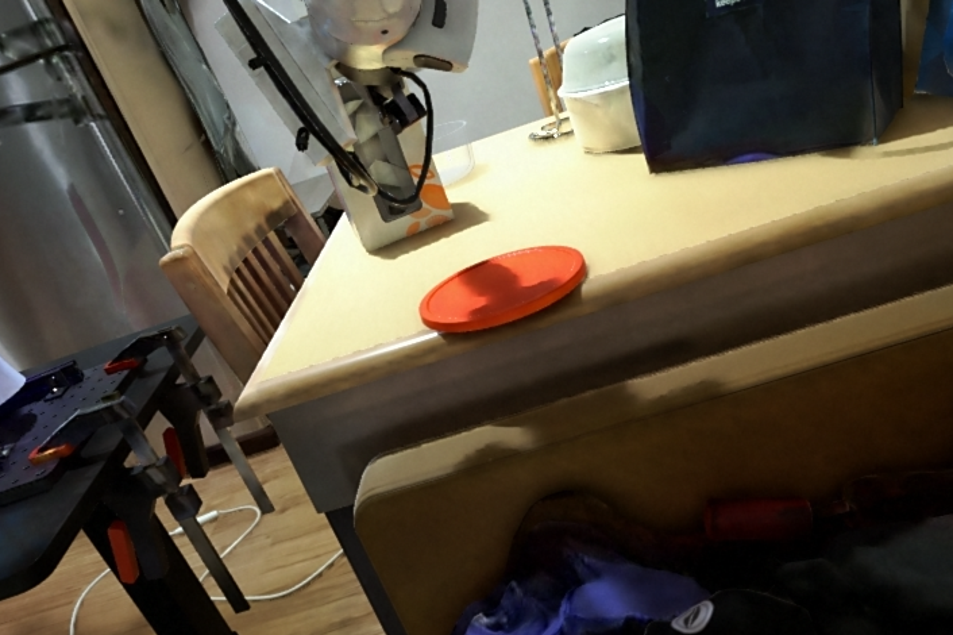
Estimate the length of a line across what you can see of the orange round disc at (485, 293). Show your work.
Actual size ≈ 15.5 cm
Endpoints: (419, 316), (585, 260)
Size in pixels = √((585 - 419)² + (316 - 260)²) = 175 px
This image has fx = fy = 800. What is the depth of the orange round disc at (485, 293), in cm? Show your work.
Distance = focal length · actual size / size in pixels = 800 · 15.5 / 175 = 70.9 cm
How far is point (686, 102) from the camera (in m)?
0.864
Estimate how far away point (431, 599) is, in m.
0.702
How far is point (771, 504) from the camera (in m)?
0.643
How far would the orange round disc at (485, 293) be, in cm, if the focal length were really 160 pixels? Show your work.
Distance = focal length · actual size / size in pixels = 160 · 15.5 / 175 = 14.2 cm
